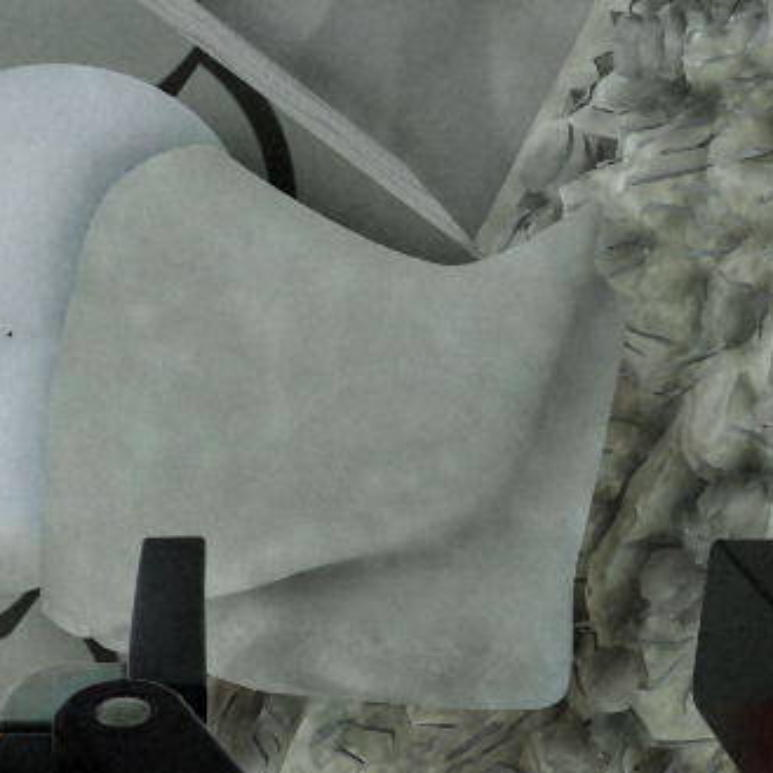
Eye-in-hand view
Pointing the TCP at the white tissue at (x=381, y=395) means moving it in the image up.
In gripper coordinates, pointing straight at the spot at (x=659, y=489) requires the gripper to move down.
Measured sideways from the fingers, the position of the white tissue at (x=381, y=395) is 0.004 m left.
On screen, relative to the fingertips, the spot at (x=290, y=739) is lower.
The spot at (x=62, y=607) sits 0.075 m from the gripper's fingertips.
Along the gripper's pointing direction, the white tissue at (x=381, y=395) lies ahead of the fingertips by 0.028 m.
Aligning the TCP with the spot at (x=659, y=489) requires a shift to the right.
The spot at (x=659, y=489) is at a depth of 0.231 m.
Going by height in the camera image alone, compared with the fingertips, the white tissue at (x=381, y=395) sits higher.
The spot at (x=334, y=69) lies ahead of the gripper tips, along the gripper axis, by 0.175 m.
